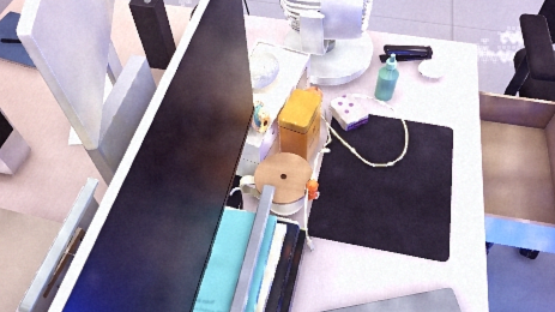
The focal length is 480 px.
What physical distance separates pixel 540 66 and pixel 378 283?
0.78 meters

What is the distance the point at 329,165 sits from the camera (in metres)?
0.94

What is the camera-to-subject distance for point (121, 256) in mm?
392

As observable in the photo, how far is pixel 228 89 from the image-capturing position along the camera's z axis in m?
0.62

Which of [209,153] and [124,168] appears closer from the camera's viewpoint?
[124,168]

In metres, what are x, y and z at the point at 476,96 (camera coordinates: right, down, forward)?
(0.436, -0.130, 1.032)

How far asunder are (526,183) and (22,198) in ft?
3.57

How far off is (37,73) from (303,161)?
669mm

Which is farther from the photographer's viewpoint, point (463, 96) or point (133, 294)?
point (463, 96)

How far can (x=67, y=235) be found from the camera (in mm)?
655

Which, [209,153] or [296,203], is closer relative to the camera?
[209,153]

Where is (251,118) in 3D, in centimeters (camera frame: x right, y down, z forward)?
(-4.2, -6.1, 77.6)

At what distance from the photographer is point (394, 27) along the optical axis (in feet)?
7.49

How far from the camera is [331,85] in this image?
1.06 meters

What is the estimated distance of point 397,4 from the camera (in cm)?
237.9

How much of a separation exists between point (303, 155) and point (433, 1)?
1.83 m

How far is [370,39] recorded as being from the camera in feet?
3.76
